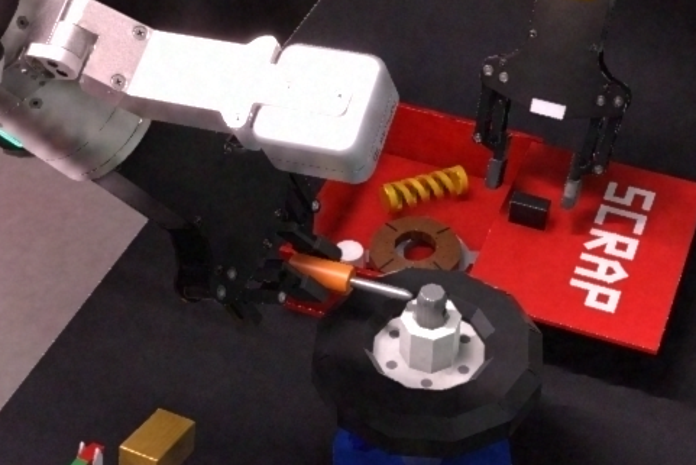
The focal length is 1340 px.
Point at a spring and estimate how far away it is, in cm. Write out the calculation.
Position in the image: (389, 196)
Opposite edges: (380, 200), (467, 178)
Size in the image = sqrt((467 - 380)**2 + (200 - 178)**2) = 90 px
True size ~ 6.1 cm
Depth = focal length * true size / size in the image = 1340 * 6.1 / 90 = 90.8 cm
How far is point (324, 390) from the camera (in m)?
0.660
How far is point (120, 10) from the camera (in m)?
1.777
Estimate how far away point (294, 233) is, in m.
0.645
